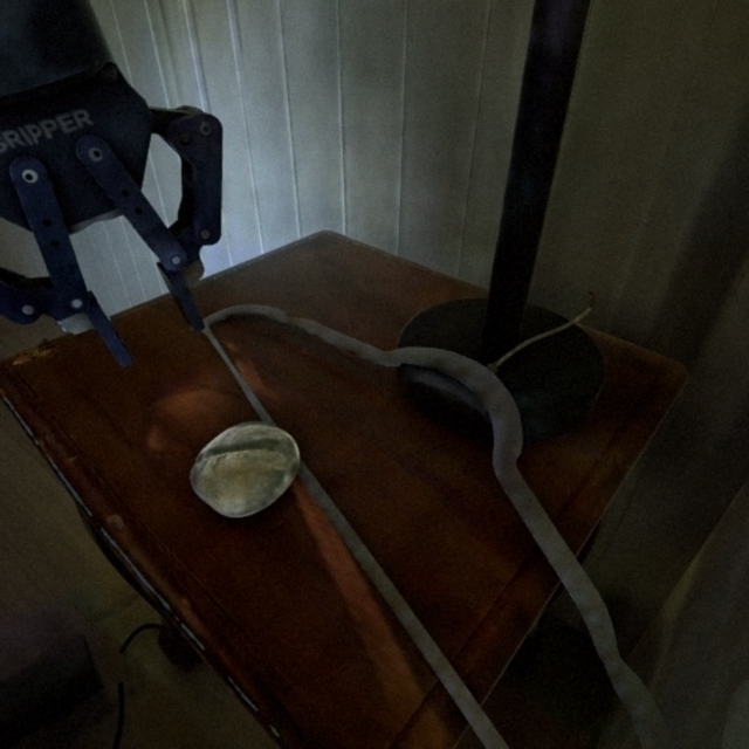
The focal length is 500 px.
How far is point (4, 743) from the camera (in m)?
0.563
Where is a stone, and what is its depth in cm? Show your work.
Location: (252, 448)
Edge pixels: (209, 504), (283, 430)
Size in the image = sqrt((283 - 209)^2 + (504 - 430)^2) = 105 px
True size: about 5.7 cm
Distance from the camera = focal length * true size / size in the image = 500 * 5.7 / 105 = 27.1 cm
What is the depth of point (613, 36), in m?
0.372
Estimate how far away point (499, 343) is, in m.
0.346
